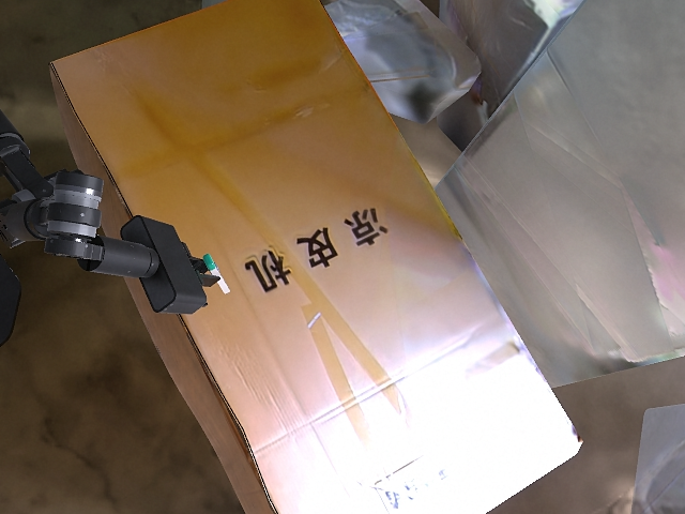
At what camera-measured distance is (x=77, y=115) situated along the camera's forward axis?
4.565ft

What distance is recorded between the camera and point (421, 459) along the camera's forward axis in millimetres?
1323

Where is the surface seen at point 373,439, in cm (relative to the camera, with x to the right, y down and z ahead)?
(5.5, 33.1, 131.9)

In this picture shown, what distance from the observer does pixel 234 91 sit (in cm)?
146.3

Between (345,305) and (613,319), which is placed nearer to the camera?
(345,305)

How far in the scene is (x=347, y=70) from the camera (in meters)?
1.523

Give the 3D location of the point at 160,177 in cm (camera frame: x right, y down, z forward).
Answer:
(-34.8, -15.2, 138.6)

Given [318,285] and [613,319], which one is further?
[613,319]

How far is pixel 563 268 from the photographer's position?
1627mm

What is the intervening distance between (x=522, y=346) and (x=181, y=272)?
711 millimetres

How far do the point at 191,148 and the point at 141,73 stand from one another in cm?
18.5

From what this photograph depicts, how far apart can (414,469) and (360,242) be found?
1.432 feet

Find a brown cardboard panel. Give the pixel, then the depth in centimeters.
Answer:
[173,348], 144.1 centimeters

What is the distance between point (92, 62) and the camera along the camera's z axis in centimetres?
142.6

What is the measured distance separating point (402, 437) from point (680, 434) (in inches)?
48.26

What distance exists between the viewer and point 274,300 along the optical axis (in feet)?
4.455

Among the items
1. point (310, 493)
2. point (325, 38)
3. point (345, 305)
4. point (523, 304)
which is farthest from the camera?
point (523, 304)

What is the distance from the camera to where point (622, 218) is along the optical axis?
1.365 m
